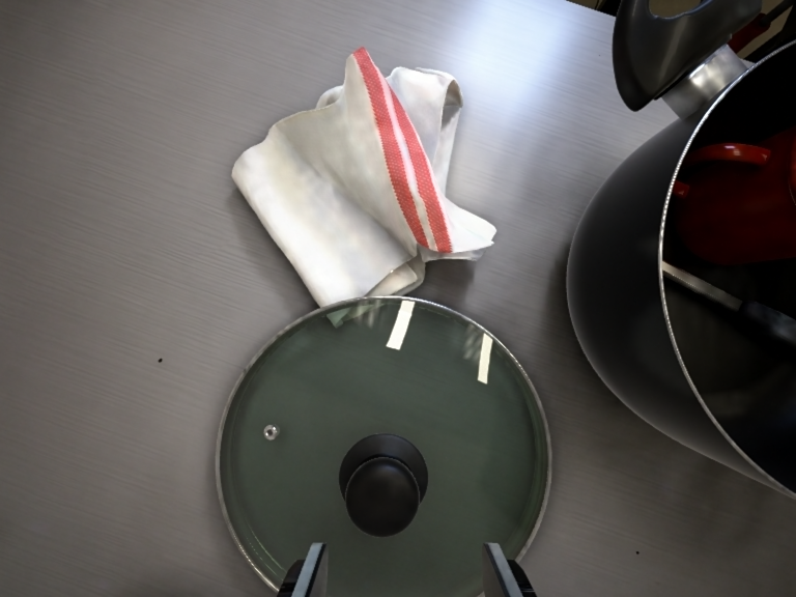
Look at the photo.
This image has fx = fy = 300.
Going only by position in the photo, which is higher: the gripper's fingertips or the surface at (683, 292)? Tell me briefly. The surface at (683, 292) is higher in the photo.
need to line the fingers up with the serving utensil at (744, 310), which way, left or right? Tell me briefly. The serving utensil at (744, 310)? right.
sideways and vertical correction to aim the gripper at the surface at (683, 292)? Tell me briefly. About 0.226 m to the right and 0.129 m up.
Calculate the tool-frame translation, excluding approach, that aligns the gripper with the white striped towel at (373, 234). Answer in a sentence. To center the white striped towel at (373, 234) on the tool axis, the gripper moves 0.022 m to the left and 0.175 m up.
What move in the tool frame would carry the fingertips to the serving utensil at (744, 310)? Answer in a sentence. In the end effector's own frame, reaching the serving utensil at (744, 310) takes a move of 0.259 m to the right, 0.115 m up and 0.079 m forward.
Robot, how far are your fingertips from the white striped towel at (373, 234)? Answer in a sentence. Distance is 0.195 m.
